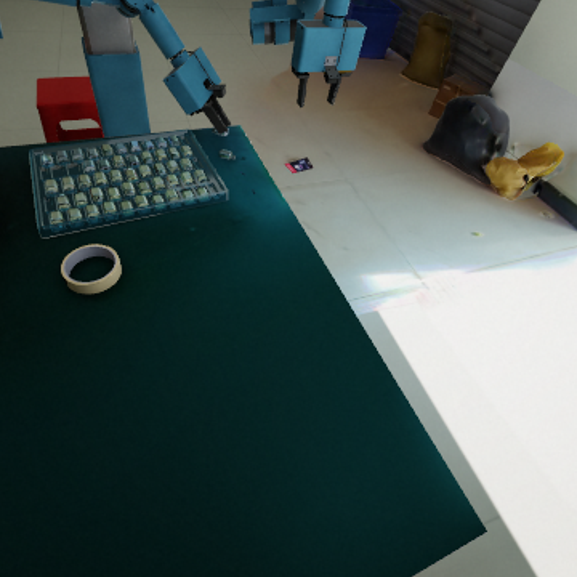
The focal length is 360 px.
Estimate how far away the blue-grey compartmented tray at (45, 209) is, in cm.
72.6
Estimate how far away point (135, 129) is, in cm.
114.3
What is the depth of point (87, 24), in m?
0.914
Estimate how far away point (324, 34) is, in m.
0.724
